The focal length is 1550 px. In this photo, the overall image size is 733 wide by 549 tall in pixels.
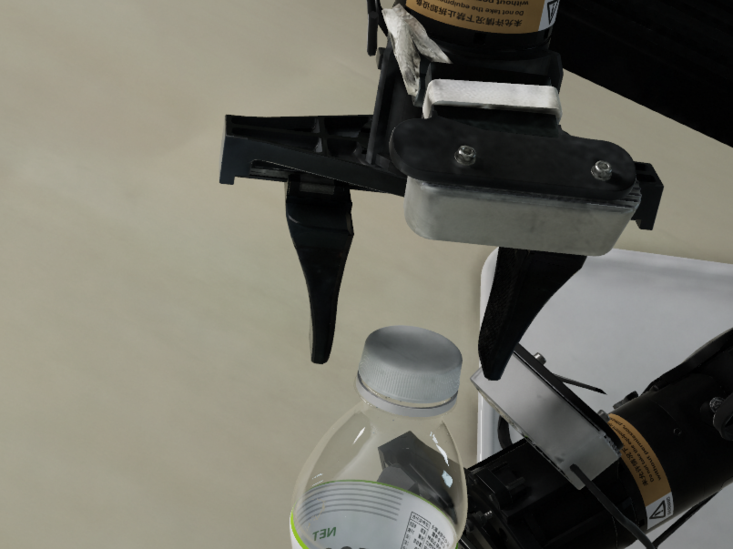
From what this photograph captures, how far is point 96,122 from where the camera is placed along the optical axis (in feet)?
3.119

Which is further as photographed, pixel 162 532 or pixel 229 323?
pixel 229 323

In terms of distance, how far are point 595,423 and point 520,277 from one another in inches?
3.19

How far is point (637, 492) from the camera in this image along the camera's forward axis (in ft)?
2.260

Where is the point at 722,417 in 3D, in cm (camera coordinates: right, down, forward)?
(15.7, 6.3, 68.1)

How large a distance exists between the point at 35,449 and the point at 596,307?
1.113 ft

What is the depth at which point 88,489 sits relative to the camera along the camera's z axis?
82.6cm

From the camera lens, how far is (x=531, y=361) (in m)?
0.658

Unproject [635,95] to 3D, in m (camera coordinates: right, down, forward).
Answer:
(0.242, -0.161, 1.390)

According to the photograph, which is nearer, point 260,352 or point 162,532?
point 162,532

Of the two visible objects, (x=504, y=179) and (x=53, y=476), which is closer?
(x=504, y=179)

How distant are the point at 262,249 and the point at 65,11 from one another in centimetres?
21.3

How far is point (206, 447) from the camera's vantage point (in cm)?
84.9

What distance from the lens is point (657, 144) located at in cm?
100.8

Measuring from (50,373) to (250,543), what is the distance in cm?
14.7

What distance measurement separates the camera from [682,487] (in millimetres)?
698

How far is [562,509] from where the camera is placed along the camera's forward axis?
2.210ft
